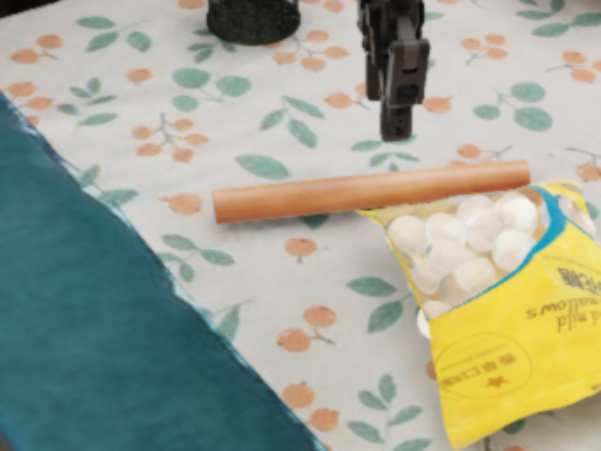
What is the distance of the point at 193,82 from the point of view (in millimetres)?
1279

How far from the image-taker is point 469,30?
1.341 metres

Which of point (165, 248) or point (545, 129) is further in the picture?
point (545, 129)

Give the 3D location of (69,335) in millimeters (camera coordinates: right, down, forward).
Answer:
(-157, 75, 1040)

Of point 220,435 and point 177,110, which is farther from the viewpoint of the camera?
point 177,110

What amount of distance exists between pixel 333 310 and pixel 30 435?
22.3 centimetres

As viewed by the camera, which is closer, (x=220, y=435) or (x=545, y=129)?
(x=220, y=435)

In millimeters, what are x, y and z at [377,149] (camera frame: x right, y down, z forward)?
(62, -61, 1201)

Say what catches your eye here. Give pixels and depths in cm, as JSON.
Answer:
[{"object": "black mesh pen cup", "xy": [250, 16], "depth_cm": 135.7}, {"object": "wooden rod", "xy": [253, 209], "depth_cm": 111.4}]

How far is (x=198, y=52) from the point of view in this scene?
1318 millimetres

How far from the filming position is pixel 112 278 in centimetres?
108.6

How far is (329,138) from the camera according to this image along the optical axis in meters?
1.213

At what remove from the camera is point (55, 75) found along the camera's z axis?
4.238 ft

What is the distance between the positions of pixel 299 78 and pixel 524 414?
0.459 meters

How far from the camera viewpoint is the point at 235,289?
1.071 m

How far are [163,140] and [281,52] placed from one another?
162 mm

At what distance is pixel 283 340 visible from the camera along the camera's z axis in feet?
3.374

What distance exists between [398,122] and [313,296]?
137 millimetres
